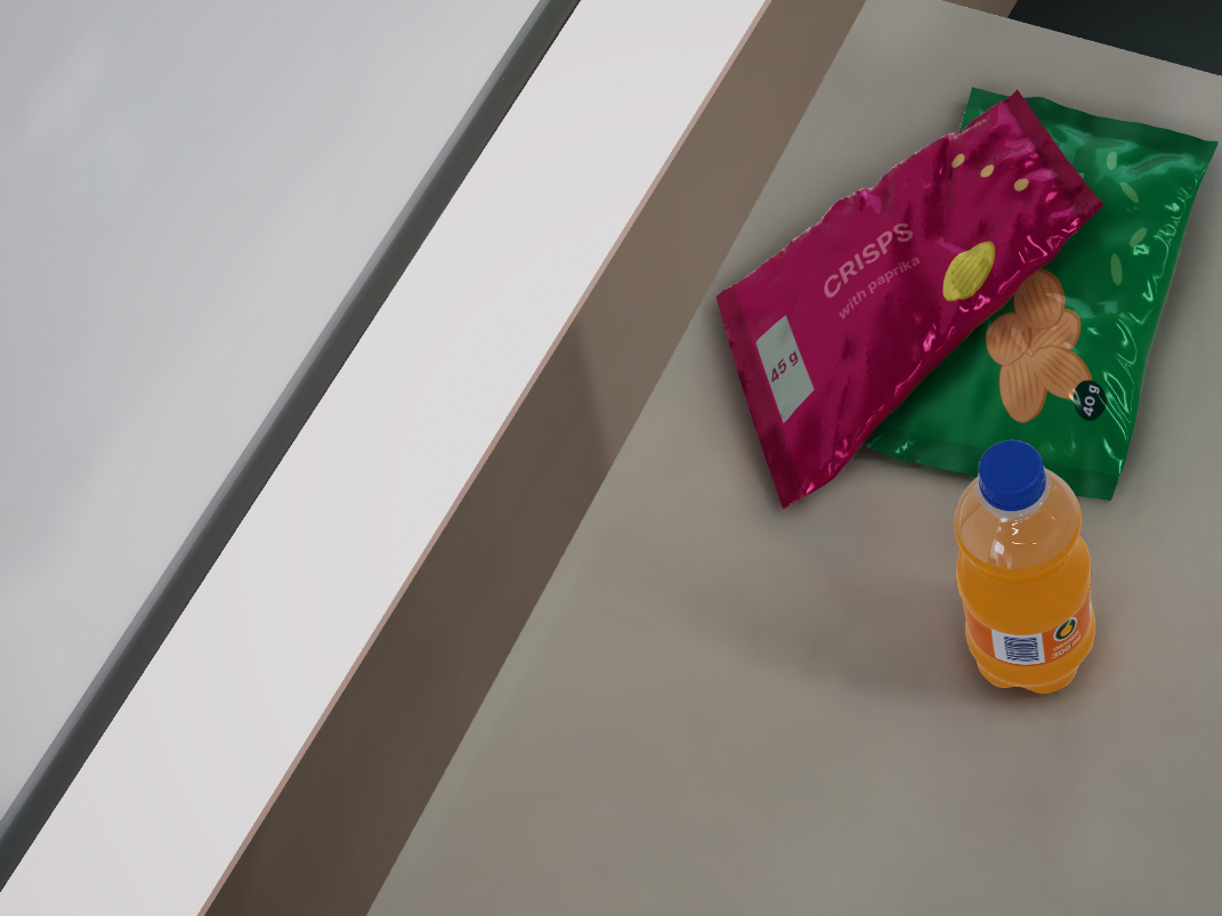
**How far away does the orange drink bottle at column 1045, row 647 sit from the point where this was shot? No need to be exact.**
1.8 metres

**Give the depth of the pink snack bag at column 827, row 384 relative to the camera. No need to be exact.**
1.9 metres

**Could you tell me how long the pink snack bag at column 827, row 384 is in the real world? No need to be exact.**
0.2 metres

**Estimate the distance that separates the orange drink bottle at column 1045, row 647 and the pink snack bag at column 827, row 384. No need to be exact.**
0.2 metres

